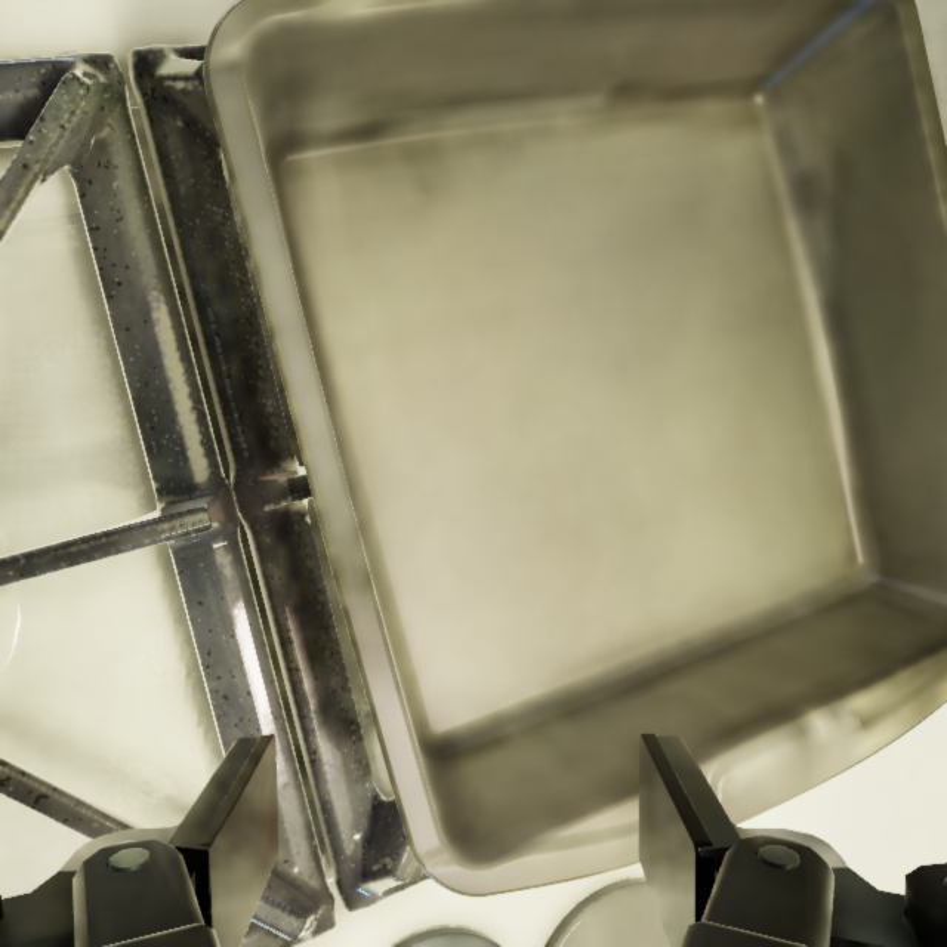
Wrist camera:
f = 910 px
[request] Which is the shorter reach from the fingertips, the grate at (357,841) or the burner grate at (96,123)? Use a full sentence.
[reply] Of the grate at (357,841) and the burner grate at (96,123), the fingers are closer to the grate.
[request] How much approach distance remains between the fingertips and point (318,489)? A rough figure will do. Use a full sentence.
[reply] Ignoring sideways offset, point (318,489) is ahead of the fingertips along the gripper's pointing direction by 5 cm.
[request] left or right of the jaws: point (710,657)
Use a full sentence.
[reply] To center on point (710,657), the arm must translate right.
[request] Where does point (70,850) sit relative to the end effector, in its frame, along all three axes? A rough figure will do. Use a full sentence.
[reply] The fingertips will meet point (70,850) after a gripper-frame move of 12 cm left, 8 cm down and 12 cm forward.
[request] With depth held fixed, what translation aligns the gripper with point (318,489)? A rough figure will do. Use a full sentence.
[reply] In the plane normal to the approach direction, the tool must move to align with point (318,489) by 3 cm left and 4 cm up.
[request] How deep is point (710,657) relative to the fingertips, in the gripper's pointing direction? A rough figure will do. Use a full sentence.
[reply] Depth-wise, along the approach, point (710,657) lies in front of the fingers by 14 cm.
